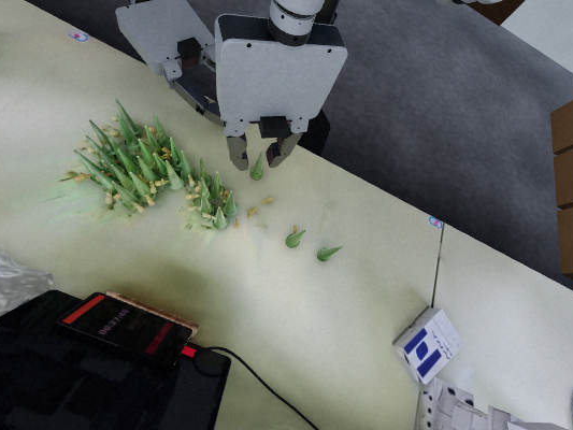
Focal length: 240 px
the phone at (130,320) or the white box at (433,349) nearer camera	The phone.
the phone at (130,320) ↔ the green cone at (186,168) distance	27.9 cm.
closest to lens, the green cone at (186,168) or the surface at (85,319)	The surface at (85,319).
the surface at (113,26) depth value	148.6 cm.
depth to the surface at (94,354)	31.4 cm.
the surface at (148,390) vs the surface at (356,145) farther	The surface at (356,145).
